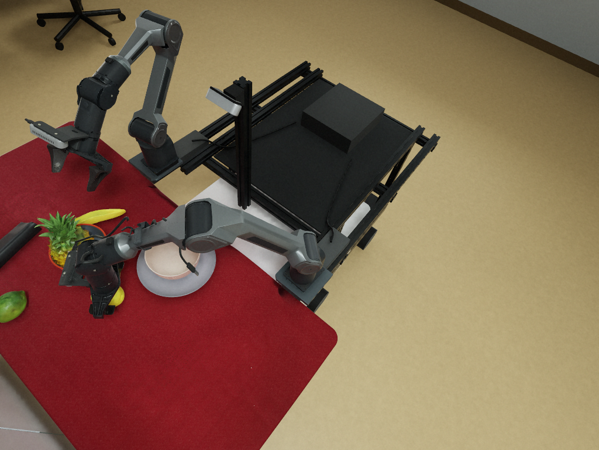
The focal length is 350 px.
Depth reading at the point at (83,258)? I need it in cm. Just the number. 68.6
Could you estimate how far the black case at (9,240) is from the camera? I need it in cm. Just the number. 98.2
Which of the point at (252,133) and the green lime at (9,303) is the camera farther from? point at (252,133)
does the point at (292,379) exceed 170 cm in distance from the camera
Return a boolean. False
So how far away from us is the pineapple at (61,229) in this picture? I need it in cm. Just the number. 87.5
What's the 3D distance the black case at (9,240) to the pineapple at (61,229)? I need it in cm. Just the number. 24.2
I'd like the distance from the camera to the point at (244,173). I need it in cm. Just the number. 101.4
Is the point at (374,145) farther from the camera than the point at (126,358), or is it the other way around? point at (374,145)
